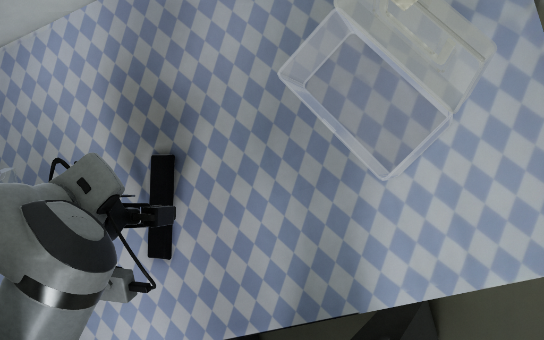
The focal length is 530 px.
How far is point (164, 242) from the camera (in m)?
0.84
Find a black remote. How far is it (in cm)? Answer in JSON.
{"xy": [159, 197], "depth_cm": 84.5}
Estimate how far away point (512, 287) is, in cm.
132.1
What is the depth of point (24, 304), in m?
0.51
